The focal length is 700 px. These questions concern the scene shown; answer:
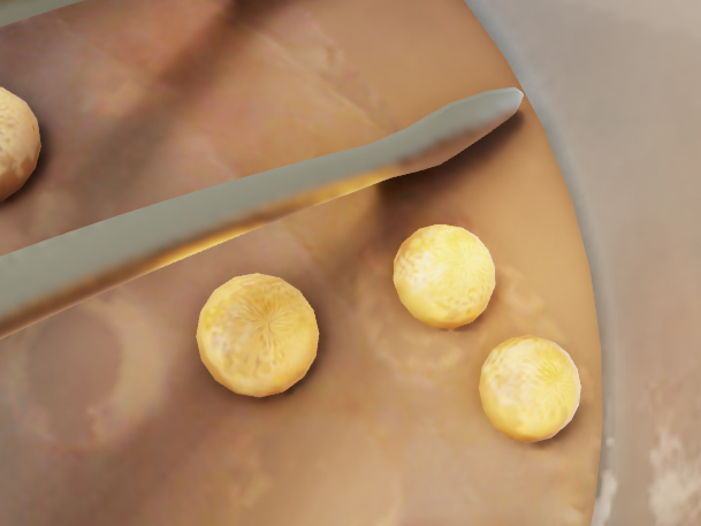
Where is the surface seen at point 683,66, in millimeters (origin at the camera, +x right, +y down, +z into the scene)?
(75, -48, 145)

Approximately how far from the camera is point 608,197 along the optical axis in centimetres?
17.7

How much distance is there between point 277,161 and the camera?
0.535ft

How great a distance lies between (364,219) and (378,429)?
0.162ft

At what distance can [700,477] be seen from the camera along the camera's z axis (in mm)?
135

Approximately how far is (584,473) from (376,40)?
0.413 ft

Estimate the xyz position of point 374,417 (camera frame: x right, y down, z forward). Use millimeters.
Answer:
(5, 34, 153)

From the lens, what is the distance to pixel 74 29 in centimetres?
15.7

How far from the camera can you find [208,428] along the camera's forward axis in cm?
14.1

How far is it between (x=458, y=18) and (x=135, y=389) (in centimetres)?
13.3

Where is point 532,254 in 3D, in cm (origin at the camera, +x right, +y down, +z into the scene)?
(4.7, -0.2, 17.7)

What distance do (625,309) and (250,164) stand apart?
101 mm

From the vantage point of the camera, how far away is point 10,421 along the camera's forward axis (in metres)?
0.130

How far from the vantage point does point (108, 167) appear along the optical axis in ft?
0.494

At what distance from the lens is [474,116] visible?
0.515 ft

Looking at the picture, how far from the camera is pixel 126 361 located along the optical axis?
5.52 inches
